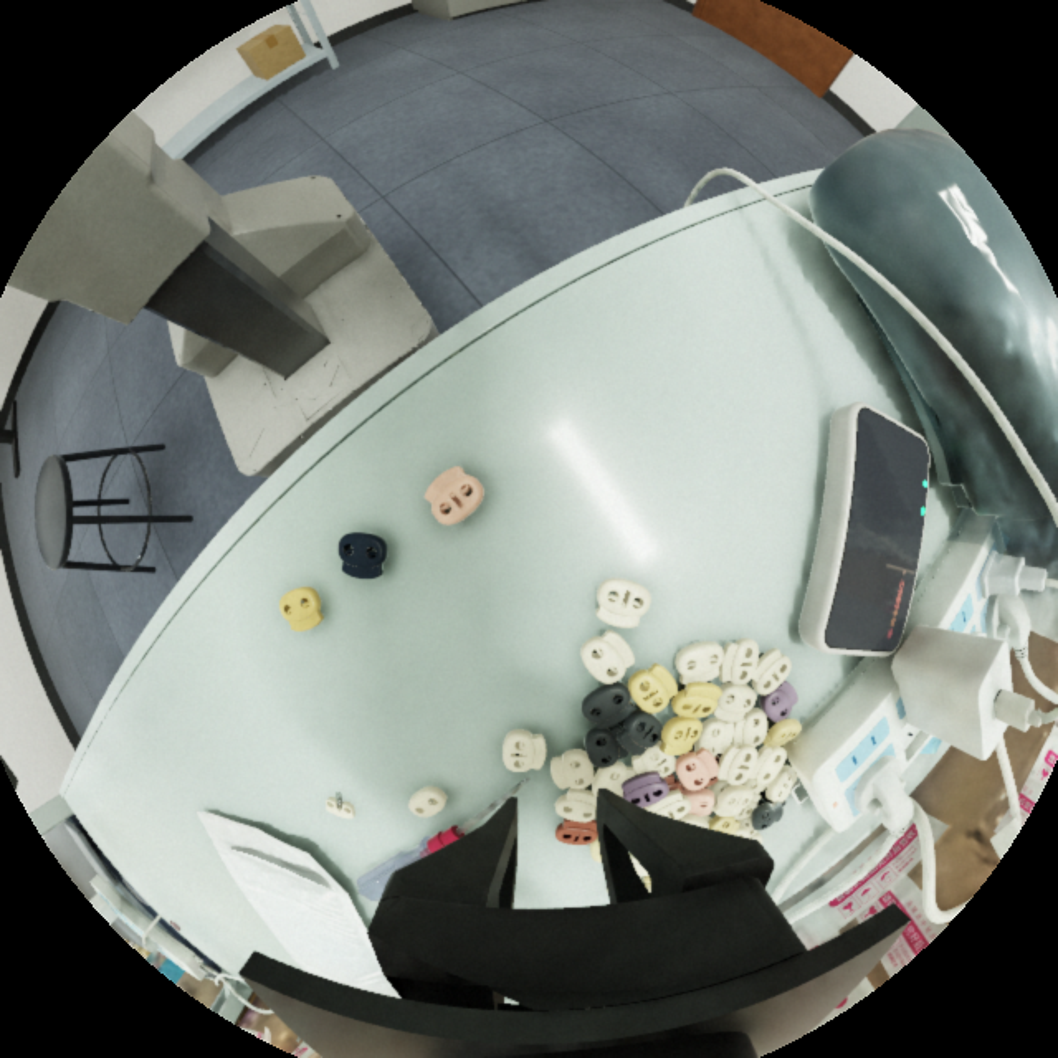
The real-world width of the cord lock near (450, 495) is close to 19 millimetres.
